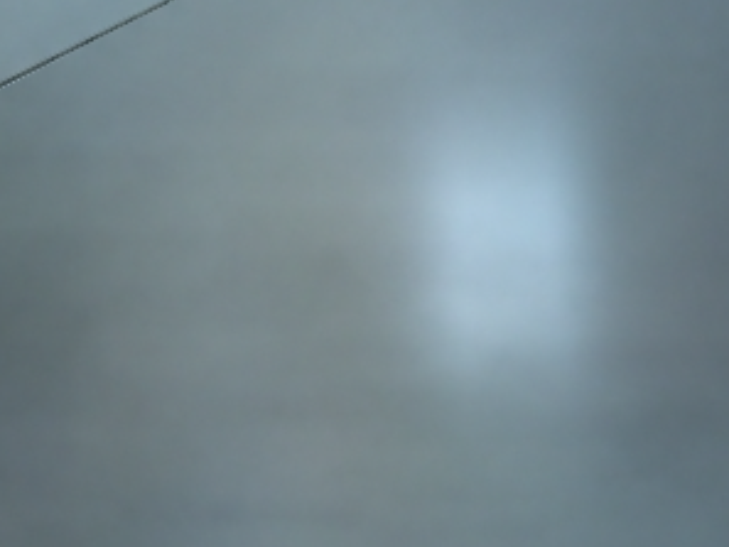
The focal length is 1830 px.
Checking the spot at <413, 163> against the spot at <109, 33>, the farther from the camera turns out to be the spot at <109, 33>.
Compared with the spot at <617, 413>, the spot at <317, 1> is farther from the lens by 5.2 centimeters.
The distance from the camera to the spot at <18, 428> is 10.5 centimeters.
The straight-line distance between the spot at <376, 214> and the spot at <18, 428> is 2.9 centimeters.
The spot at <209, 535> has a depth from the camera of 9.5 centimeters.
